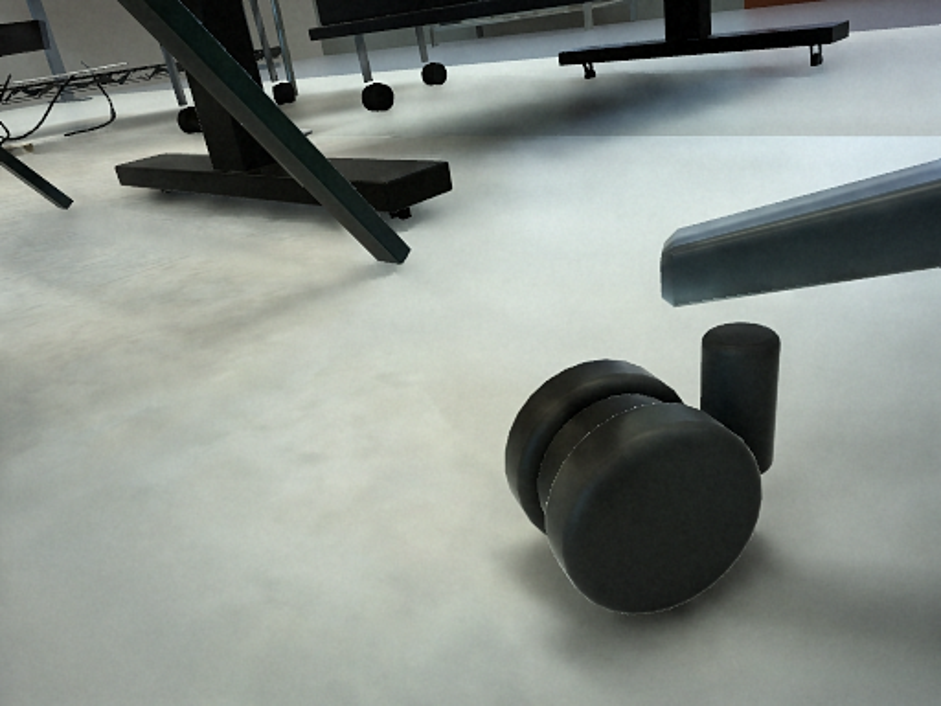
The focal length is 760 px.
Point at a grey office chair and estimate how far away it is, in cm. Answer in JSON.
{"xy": [675, 506], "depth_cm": 20.5}
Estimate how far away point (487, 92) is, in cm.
169.9
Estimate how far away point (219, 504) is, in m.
0.31
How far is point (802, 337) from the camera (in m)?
0.38
